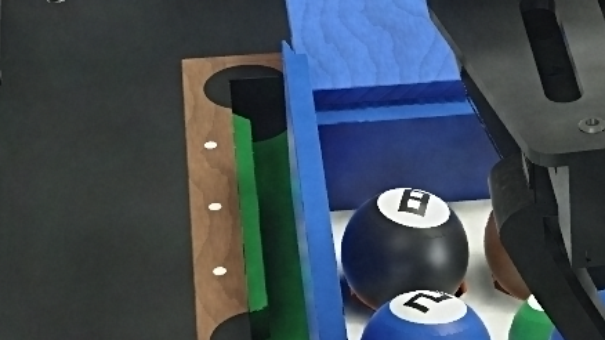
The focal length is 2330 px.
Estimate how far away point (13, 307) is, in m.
0.835
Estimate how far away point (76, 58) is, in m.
0.971
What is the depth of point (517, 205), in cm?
45.0
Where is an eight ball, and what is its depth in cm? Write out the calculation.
Location: (390, 234)
Edge pixels: (341, 258), (466, 233)
Apparent size = √((466 − 341)² + (258 − 233)²) = 127 px
True size ≈ 3.3 cm
Distance = focal length × true size / apparent size = 2330 × 3.3 / 127 = 60.5 cm
